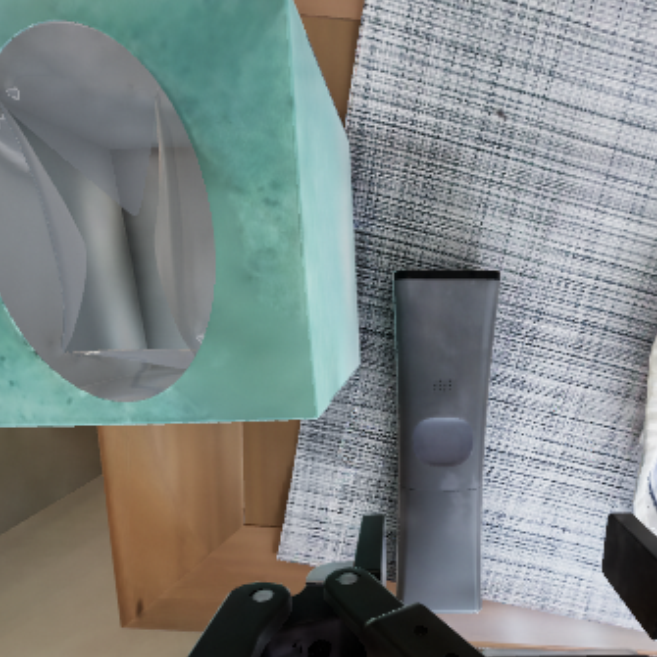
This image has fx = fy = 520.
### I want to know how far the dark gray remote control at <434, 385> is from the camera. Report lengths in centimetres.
25.7

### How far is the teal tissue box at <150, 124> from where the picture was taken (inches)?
6.7

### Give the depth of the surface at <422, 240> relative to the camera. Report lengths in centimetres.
28.2

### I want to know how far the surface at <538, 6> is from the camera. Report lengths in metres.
0.270

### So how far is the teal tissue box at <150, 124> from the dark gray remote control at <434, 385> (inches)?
6.1

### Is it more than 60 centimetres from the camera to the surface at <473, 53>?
No.

